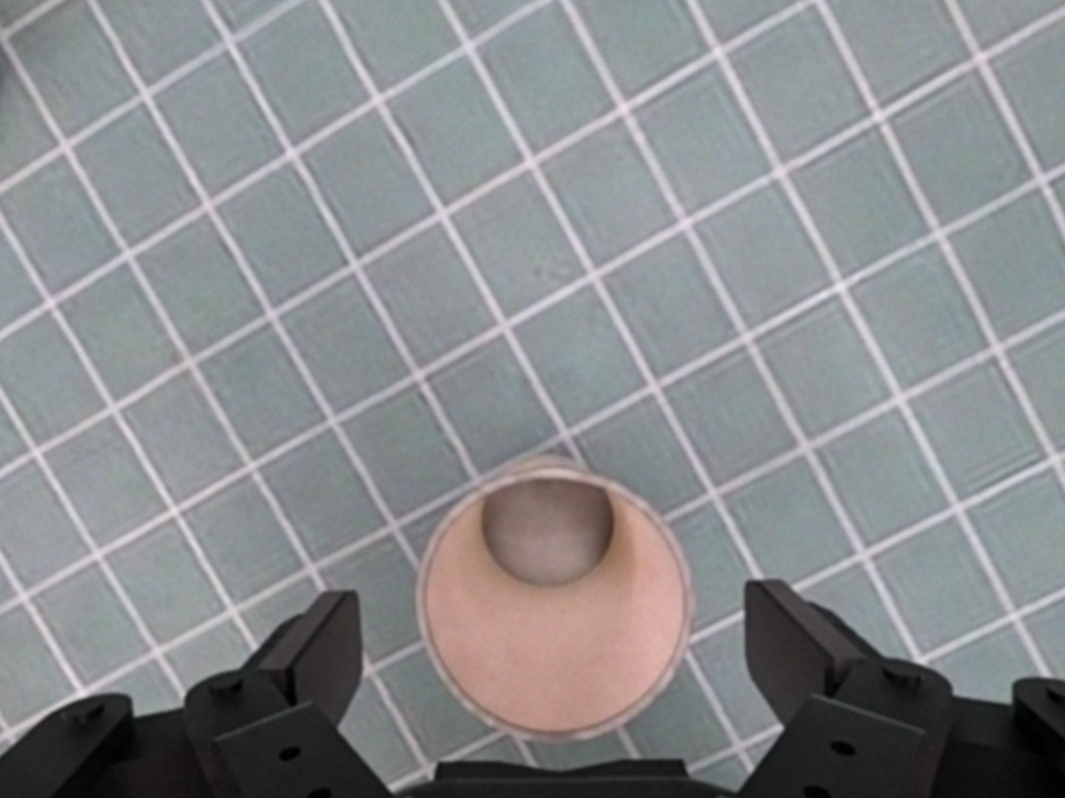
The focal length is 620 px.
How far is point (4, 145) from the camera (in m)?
0.238
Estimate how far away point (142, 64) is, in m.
0.233
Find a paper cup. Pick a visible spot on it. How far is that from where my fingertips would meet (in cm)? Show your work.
Where the fingertips would meet: pixel (549, 617), depth ~ 14.3 cm
Paper cup: pixel (589, 565), depth ~ 23.5 cm
Forward = object depth - fingertip depth = 23.5 - 14.3 = 9.2 cm
Right of the fingertips ~ 2.3 cm
Down from the fingertips ~ 1.2 cm
Straight-line distance = sqrt(forward**2 + right**2 + down**2) = sqrt(9.2**2 + 2.3**2 + 1.2**2) = 9.6 cm
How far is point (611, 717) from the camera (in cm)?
15.8
